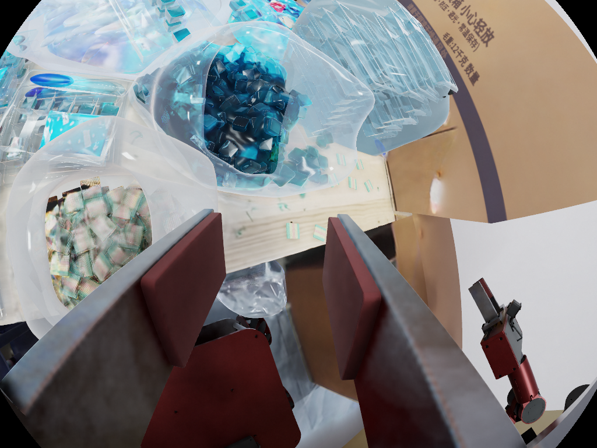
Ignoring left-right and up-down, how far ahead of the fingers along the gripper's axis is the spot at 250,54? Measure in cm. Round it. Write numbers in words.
Twenty-six centimetres.
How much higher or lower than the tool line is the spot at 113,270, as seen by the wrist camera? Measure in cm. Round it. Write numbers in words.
Six centimetres down.
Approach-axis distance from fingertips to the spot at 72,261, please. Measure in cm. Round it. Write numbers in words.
Six centimetres.
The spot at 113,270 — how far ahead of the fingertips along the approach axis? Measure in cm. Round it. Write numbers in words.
Eight centimetres.
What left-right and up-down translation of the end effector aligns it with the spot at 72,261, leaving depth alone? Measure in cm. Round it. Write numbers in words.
Twenty centimetres left, five centimetres down.
